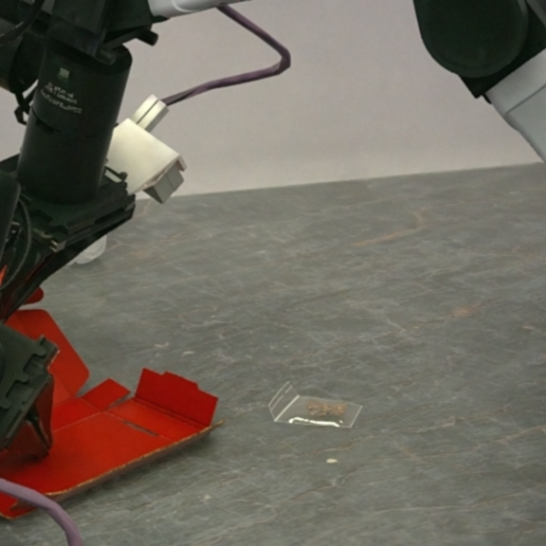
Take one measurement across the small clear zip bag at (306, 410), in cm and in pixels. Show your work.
Real span ≈ 5.7 cm
Opposite edges: (272, 399), (351, 424)
Apparent span = √((351 − 272)² + (424 − 399)²) = 83 px
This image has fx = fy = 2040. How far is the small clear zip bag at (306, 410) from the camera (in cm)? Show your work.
Distance = focal length × real span / apparent span = 2040 × 5.7 / 83 = 140.1 cm
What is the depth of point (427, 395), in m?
1.44
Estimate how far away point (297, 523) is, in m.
1.26
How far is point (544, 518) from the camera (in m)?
1.27
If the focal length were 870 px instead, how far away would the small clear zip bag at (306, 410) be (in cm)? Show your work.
Distance = focal length × real span / apparent span = 870 × 5.7 / 83 = 59.7 cm
